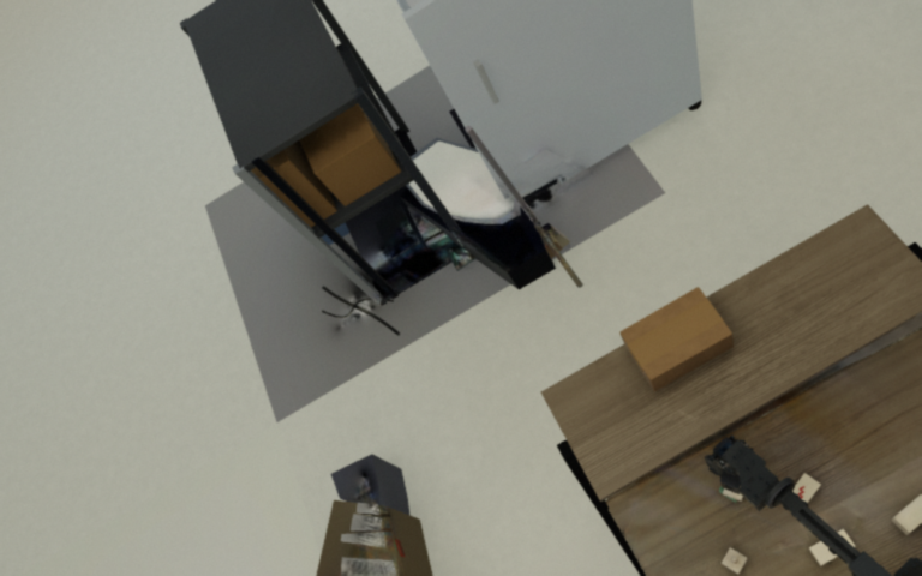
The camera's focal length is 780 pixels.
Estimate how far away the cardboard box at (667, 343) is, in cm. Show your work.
Actual span ≈ 15.1 cm
Opposite edges: (636, 362), (719, 314)
Span in the image = sqrt((719 - 636)^2 + (362 - 314)^2) = 96 px
Distance = focal length * actual span / span in the image = 780 * 15.1 / 96 = 122.7 cm
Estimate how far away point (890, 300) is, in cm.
122.6
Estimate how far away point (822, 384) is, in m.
1.332
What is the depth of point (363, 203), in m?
1.950
